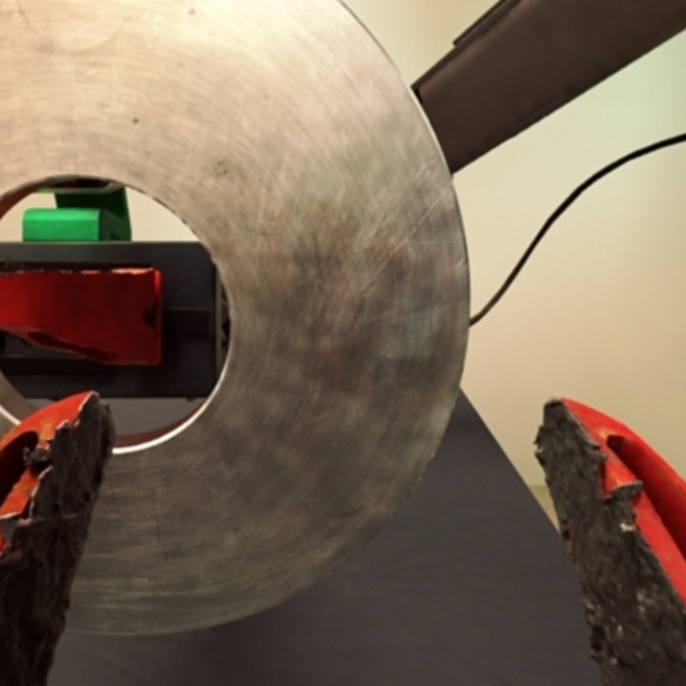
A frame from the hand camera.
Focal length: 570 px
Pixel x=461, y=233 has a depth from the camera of 0.100 m.
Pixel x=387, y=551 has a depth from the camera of 0.444 m.
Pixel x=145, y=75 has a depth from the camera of 0.093 m.
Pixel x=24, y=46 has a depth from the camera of 0.091 m.
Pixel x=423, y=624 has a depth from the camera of 0.367 m.
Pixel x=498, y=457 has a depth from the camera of 0.608 m.
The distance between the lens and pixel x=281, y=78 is 0.093 m.
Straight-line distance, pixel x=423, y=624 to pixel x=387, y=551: 0.081 m.
